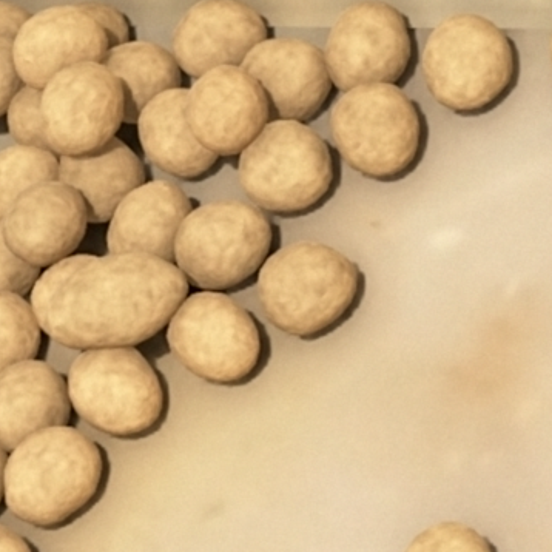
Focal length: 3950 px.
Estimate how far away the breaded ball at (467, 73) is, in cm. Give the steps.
Physical span ≈ 2.9 cm
Opposite edges: (467, 13), (467, 109)
Span in the image = 109 − 13 = 96 px
Distance from the camera = focal length × physical span ÷ span in the image = 3950 × 2.9 ÷ 96 = 119.3 cm
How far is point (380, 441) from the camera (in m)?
1.175
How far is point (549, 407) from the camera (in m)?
1.159
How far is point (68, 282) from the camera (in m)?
1.201
